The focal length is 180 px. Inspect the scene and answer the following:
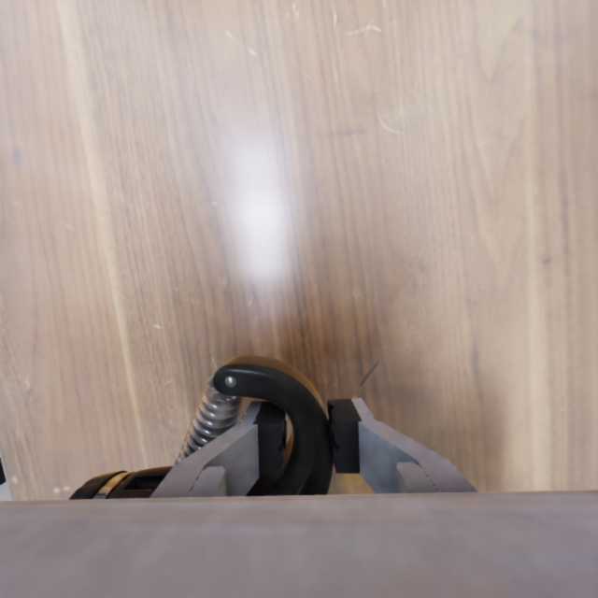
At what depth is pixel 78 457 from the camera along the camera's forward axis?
0.14 metres

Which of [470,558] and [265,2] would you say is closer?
[470,558]

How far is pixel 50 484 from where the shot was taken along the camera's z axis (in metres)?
0.14

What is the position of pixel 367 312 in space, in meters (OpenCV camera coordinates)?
(0.047, 0.009, 0.124)

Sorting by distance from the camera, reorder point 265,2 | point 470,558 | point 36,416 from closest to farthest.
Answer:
point 470,558, point 265,2, point 36,416

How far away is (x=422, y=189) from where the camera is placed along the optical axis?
11.8cm

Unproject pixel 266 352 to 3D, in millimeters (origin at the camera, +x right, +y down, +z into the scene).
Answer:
(-23, 38, 127)

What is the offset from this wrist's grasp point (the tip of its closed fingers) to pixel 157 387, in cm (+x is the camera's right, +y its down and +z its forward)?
(-10.5, 1.2, 4.9)

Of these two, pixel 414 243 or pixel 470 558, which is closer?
pixel 470 558

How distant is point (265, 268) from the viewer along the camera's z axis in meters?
0.12

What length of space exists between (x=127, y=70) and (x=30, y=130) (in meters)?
0.07

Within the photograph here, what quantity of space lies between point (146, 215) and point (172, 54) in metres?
0.10

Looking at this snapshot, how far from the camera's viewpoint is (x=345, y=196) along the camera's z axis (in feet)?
0.39

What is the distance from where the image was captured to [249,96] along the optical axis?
11.5cm

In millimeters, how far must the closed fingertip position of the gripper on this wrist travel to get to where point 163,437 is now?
125

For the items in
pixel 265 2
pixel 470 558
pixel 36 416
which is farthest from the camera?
pixel 36 416

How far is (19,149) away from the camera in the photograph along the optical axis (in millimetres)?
119

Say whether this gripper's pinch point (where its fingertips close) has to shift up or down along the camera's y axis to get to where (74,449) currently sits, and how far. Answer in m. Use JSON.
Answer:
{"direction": "down", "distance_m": 0.060}

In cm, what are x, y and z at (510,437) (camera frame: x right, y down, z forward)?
(15.1, 9.9, 12.9)

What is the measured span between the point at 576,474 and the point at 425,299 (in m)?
0.17

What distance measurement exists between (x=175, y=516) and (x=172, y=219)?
143 mm

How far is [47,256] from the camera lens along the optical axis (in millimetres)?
124

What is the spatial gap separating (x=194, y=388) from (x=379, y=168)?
7.67 inches

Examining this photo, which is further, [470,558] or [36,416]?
[36,416]

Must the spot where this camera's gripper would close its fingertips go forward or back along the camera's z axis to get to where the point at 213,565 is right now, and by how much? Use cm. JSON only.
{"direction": "back", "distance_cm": 5.9}

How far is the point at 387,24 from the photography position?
0.11 m
